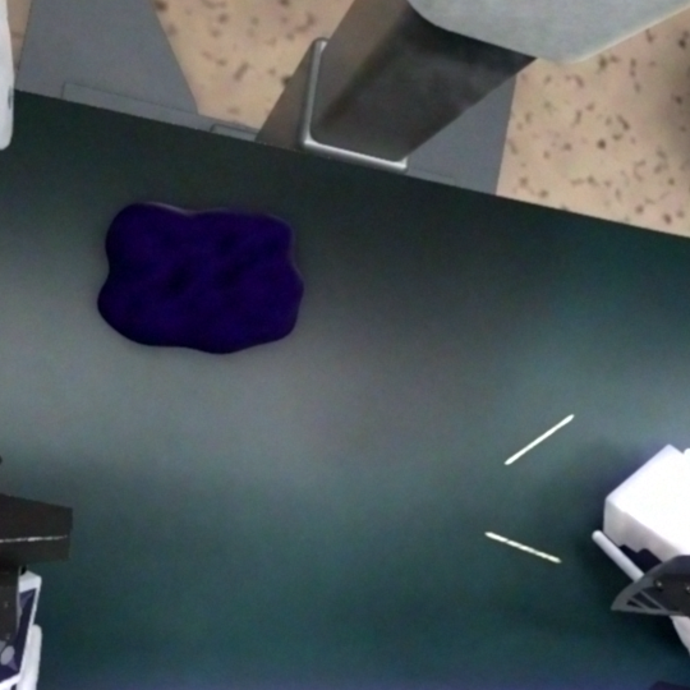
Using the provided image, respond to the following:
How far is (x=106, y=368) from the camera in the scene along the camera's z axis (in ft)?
1.978

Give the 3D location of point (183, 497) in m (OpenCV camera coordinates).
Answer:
(-0.118, 0.112, 0.613)

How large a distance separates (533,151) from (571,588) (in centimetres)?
104.2

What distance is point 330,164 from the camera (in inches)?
25.71

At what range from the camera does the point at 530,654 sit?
0.684 metres

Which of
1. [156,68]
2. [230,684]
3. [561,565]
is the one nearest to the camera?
[230,684]

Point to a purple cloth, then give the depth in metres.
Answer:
(242,258), 0.610 metres

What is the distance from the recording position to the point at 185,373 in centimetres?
61.7

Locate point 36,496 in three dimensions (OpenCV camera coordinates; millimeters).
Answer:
(-214, 105, 587)

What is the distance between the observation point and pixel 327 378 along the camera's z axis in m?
0.646

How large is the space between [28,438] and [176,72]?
2.929 feet

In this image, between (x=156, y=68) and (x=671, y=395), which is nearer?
(x=671, y=395)

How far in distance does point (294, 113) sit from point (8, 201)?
32.1 centimetres

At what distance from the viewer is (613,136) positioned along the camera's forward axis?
5.227 feet

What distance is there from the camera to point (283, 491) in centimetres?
63.3

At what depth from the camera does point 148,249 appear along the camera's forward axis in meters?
0.592

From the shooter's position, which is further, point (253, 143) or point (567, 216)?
point (567, 216)

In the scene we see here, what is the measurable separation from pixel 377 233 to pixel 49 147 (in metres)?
0.251
